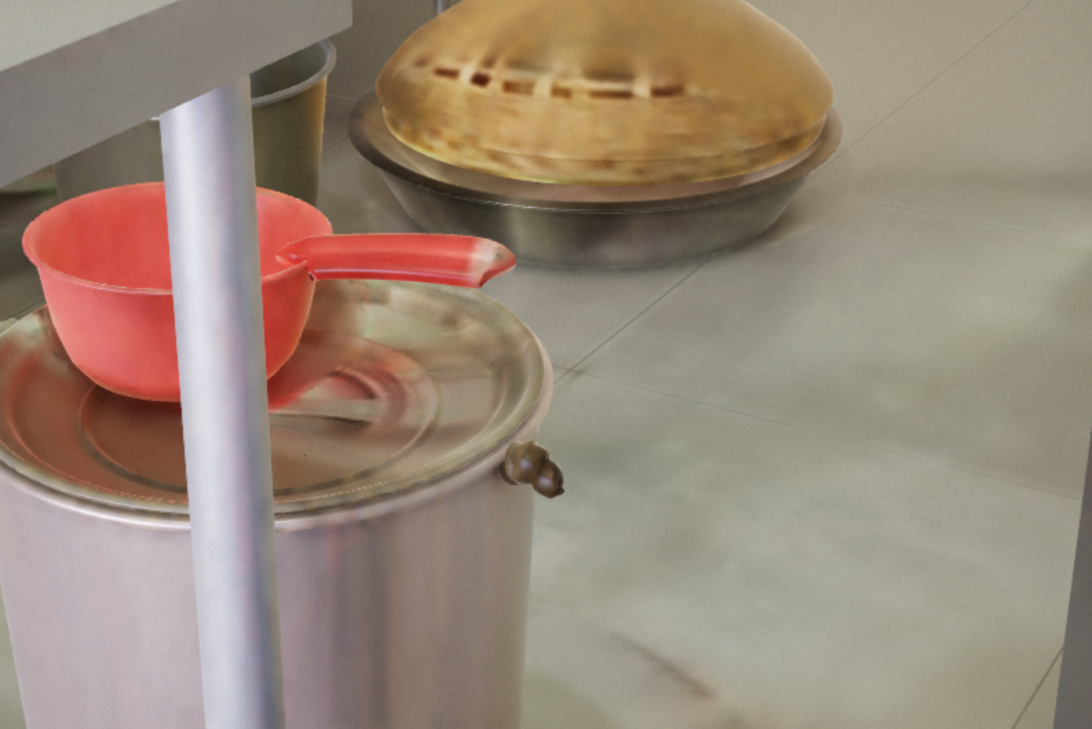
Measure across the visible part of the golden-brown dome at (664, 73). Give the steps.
Physical size: about 54.5 cm
Endpoints: (379, 73), (827, 73)
Apparent size = 827 - 379 = 448 px
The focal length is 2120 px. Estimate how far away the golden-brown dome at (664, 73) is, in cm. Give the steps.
Distance = focal length * physical size / apparent size = 2120 * 54.5 / 448 = 257.9 cm
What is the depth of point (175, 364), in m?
1.195
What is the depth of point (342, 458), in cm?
118.0
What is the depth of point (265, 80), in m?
2.332
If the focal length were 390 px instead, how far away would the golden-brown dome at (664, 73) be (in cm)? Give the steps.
Distance = focal length * physical size / apparent size = 390 * 54.5 / 448 = 47.4 cm
